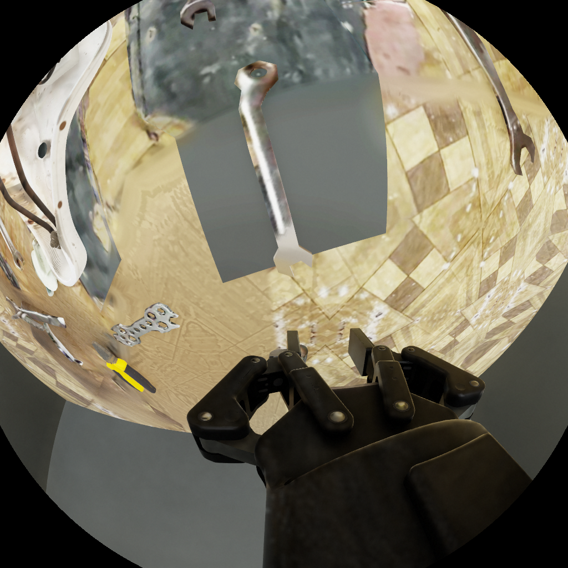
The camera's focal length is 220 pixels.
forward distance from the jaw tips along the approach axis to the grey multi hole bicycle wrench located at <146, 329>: 3 inches
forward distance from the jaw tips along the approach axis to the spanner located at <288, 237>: 1 inch
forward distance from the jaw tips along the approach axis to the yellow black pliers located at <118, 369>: 5 inches
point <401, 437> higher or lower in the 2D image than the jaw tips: lower
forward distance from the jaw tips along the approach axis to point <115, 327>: 3 inches
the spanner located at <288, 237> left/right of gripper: left
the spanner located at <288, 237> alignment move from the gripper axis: 1 inch left / 3 inches up
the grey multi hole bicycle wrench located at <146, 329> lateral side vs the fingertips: left
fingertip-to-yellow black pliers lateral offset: 14 inches left
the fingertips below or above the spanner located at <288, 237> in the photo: below
